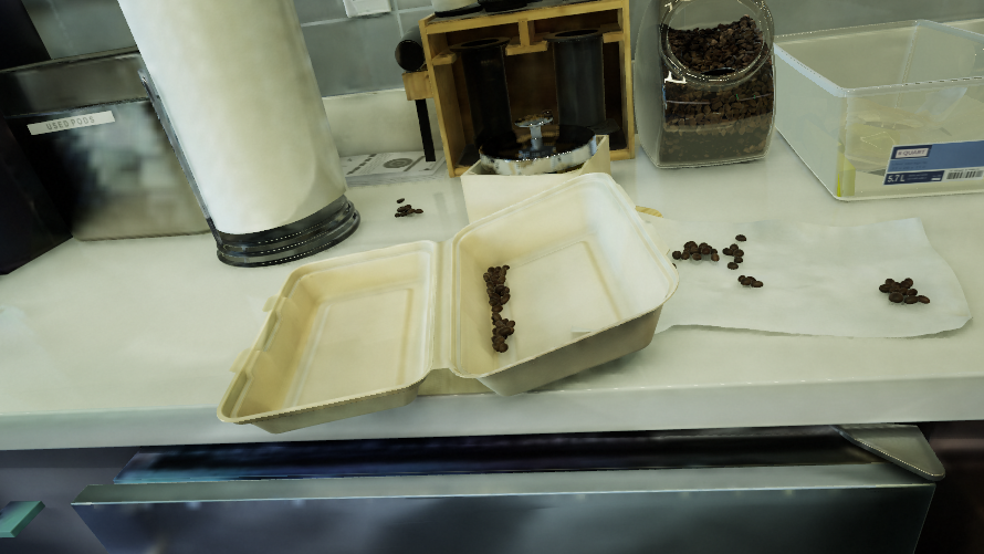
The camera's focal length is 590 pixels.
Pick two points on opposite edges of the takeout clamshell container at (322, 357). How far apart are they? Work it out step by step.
Actual span ≈ 31.4 cm
Edge pixels: (227, 388), (668, 246)
Span in the image = √((668 - 227)² + (388 - 246)²) = 463 px
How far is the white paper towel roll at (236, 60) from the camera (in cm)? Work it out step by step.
Actual span ≈ 14.6 cm
Edge pixels: (154, 85), (305, 41)
Span in the image = √((305 - 154)² + (85 - 41)²) = 157 px
Depth = focal length × actual span / span in the image = 590 × 14.6 / 157 = 54.9 cm
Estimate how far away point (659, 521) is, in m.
0.394
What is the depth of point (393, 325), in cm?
48.3
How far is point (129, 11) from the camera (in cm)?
52.7
